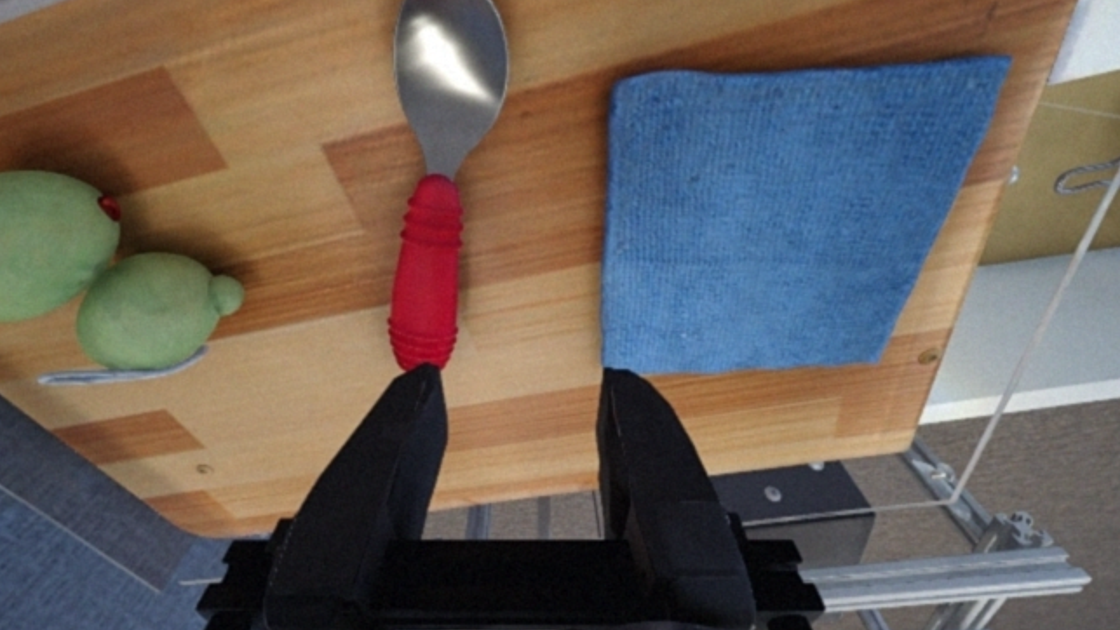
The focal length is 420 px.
For the blue folded cloth at (755, 218), the width is 10.4 cm.
In camera coordinates, the green plush toy at (35, 228) has a depth of 11.1 cm.
The red handled spoon at (439, 100) appears at a camera distance of 11.5 cm.
